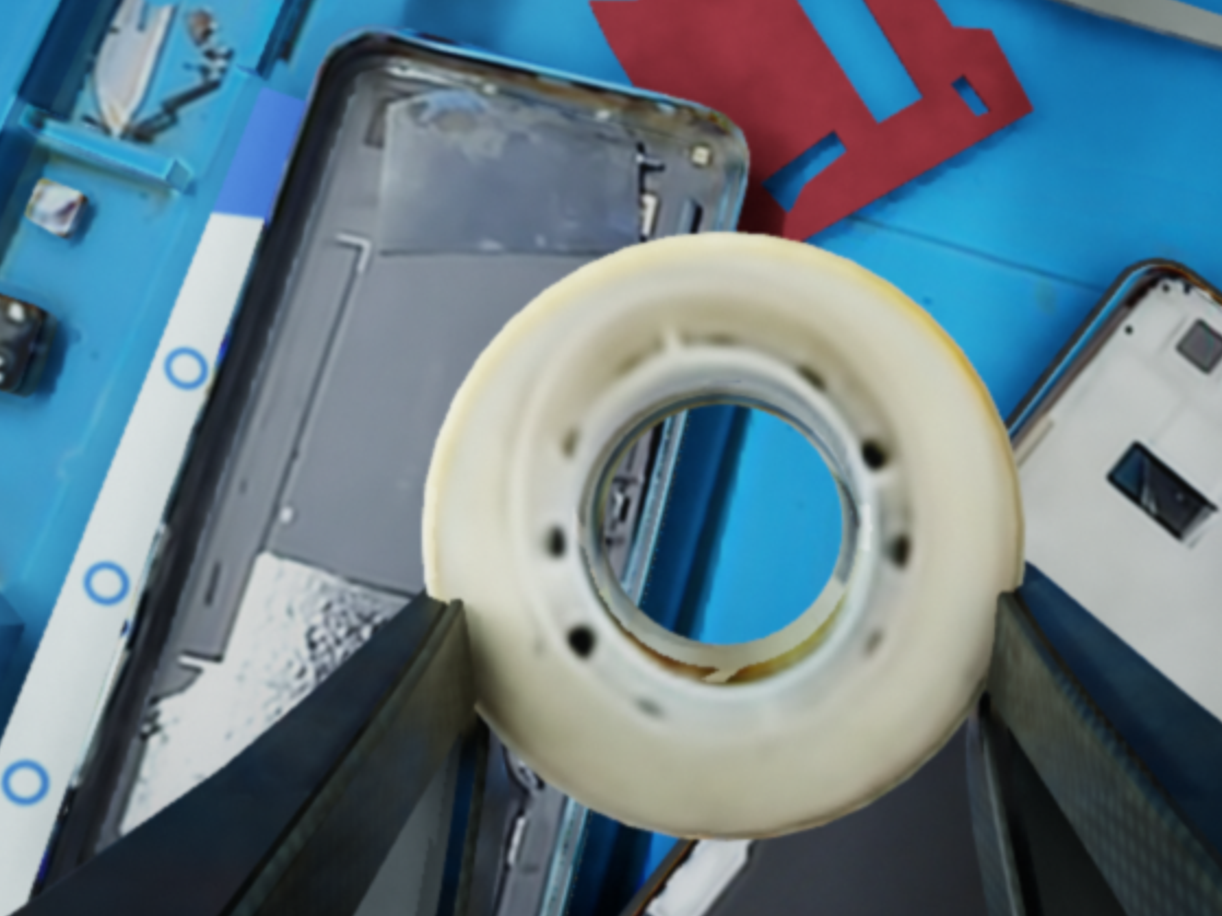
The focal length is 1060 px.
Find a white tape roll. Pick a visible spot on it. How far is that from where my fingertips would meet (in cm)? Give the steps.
Where the fingertips would meet: at (724, 621), depth: about 10.1 cm
White tape roll: at (733, 744), depth: about 9.1 cm
Ahead = object depth - fingertip depth = 9.1 - 10.1 = -1.0 cm
Right of the fingertips: about 0.1 cm
Down from the fingertips: about 0.8 cm
Total distance = sqrt(ahead^2 + right^2 + down^2) = sqrt((-1.0)^2 + 0.1^2 + 0.8^2) = 1.3 cm
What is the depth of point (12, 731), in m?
0.166
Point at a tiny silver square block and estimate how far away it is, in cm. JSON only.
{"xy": [62, 217], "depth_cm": 18.5}
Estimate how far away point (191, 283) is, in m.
0.181
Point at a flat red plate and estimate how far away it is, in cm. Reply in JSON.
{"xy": [731, 62], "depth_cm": 19.5}
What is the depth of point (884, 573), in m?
0.092
